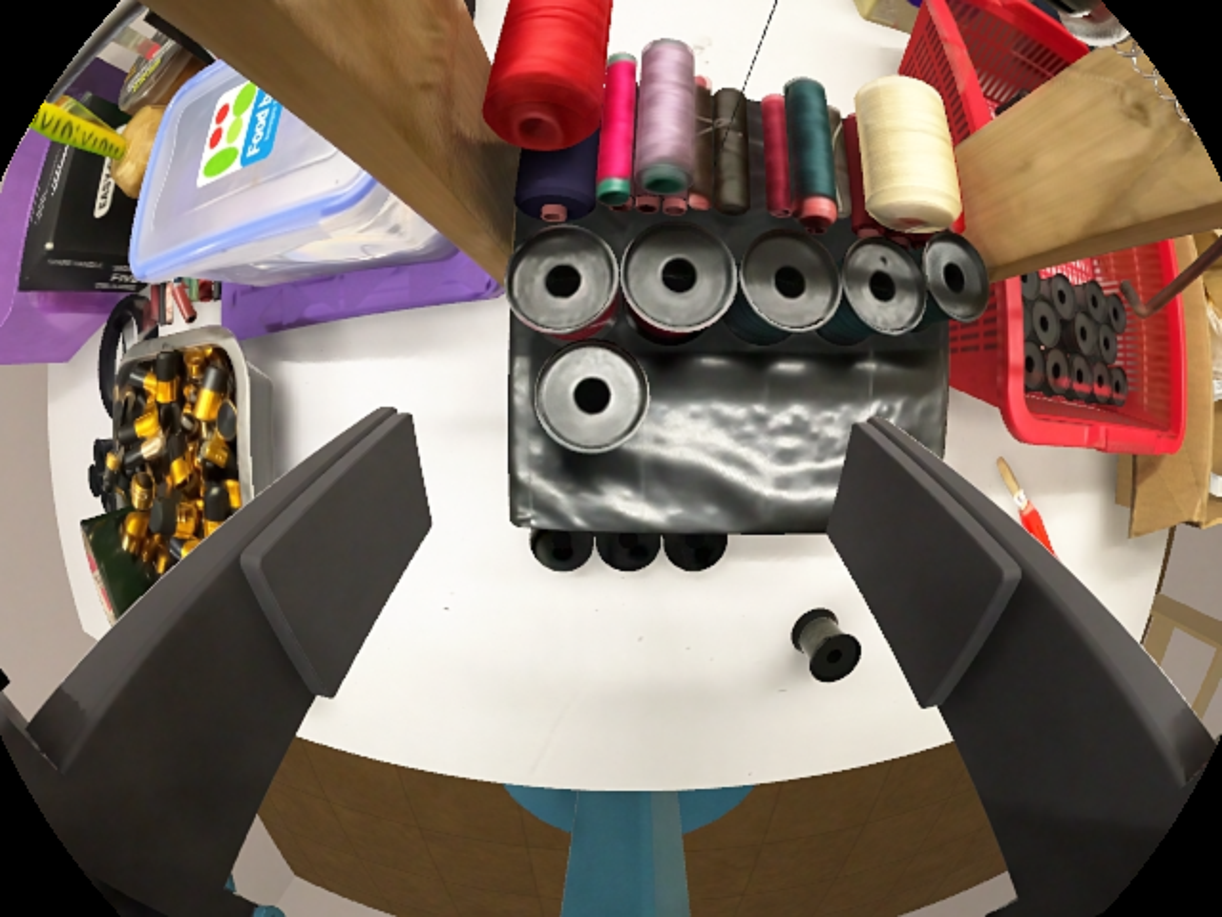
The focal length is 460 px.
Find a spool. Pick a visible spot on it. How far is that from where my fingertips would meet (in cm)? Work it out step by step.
Where the fingertips would meet: at (632, 477), depth ~ 7.5 cm
Spool: at (598, 392), depth ~ 15.3 cm
Ahead = object depth - fingertip depth = 15.3 - 7.5 = 7.8 cm
Right of the fingertips ~ -0.8 cm
Down from the fingertips ~ -2.5 cm
Straight-line distance = sqrt(ahead**2 + right**2 + down**2) = sqrt(7.8**2 + (-0.8)**2 + (-2.5)**2) = 8.2 cm
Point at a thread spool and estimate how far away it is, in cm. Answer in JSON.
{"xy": [734, 172], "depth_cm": 13.1}
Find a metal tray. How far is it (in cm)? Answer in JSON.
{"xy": [254, 383], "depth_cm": 20.9}
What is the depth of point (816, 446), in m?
0.154
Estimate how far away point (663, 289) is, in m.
0.120
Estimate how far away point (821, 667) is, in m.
0.214
